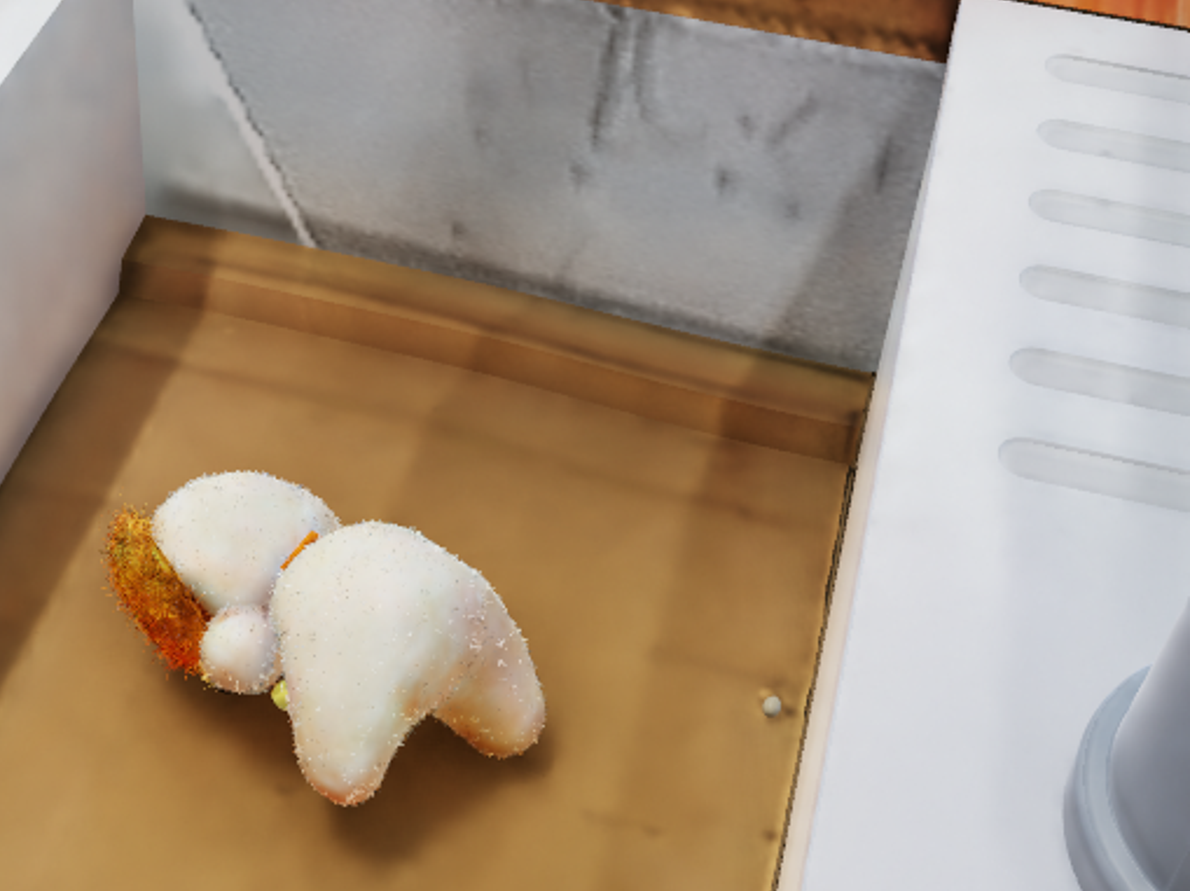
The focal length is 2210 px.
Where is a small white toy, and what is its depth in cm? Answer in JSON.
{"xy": [251, 585], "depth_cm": 34.7}
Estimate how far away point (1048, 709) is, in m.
0.255
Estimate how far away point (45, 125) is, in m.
0.383
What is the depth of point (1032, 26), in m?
0.358
